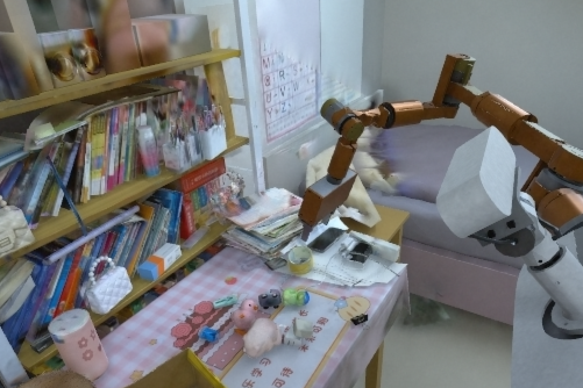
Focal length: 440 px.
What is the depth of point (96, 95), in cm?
114.4
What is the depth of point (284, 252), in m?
1.43
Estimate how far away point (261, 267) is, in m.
1.40
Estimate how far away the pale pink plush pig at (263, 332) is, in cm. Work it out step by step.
True span ≈ 9.5 cm
Edges: (255, 357), (269, 319)
Span in pixels = √((269 − 255)² + (357 − 319)²) = 40 px
Depth = focal length × true span / span in pixels = 440 × 9.5 / 40 = 104.5 cm
